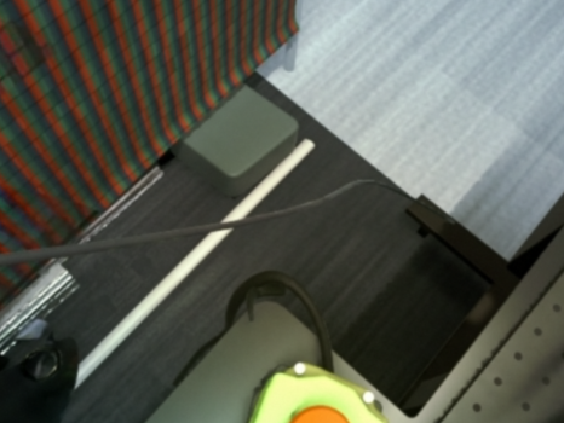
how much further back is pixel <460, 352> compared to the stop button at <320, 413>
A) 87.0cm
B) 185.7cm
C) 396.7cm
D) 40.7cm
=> A
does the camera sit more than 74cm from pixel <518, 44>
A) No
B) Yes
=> B
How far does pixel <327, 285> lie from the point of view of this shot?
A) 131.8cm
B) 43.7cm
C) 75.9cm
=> A
